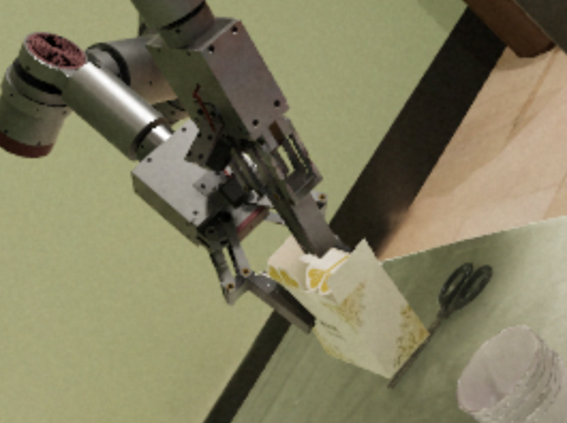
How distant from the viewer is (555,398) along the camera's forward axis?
0.904 meters

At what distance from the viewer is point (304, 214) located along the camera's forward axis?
3.062ft

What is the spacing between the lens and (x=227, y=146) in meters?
0.884

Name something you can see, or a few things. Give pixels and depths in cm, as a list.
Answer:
- black handled scissors (458, 298): 120.0 cm
- small whitish bowl (499, 377): 96.8 cm
- white gift box (354, 308): 94.5 cm

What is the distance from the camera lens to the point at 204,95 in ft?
2.856

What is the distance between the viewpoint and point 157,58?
0.888 metres

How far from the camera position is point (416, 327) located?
0.986m

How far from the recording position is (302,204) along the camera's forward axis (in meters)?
0.930
